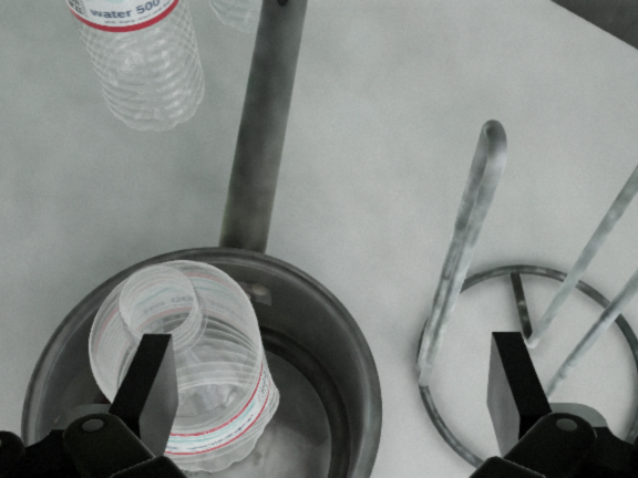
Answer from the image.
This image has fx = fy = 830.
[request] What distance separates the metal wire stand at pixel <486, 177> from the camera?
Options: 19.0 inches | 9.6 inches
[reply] 9.6 inches
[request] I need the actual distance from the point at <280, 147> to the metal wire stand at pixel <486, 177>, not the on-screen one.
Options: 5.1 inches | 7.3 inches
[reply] 7.3 inches
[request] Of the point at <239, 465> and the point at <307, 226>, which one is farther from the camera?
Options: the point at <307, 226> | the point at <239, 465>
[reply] the point at <307, 226>
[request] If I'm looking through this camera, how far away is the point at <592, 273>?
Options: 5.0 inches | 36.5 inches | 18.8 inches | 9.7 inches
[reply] 18.8 inches
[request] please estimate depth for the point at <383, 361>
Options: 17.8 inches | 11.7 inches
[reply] 17.8 inches
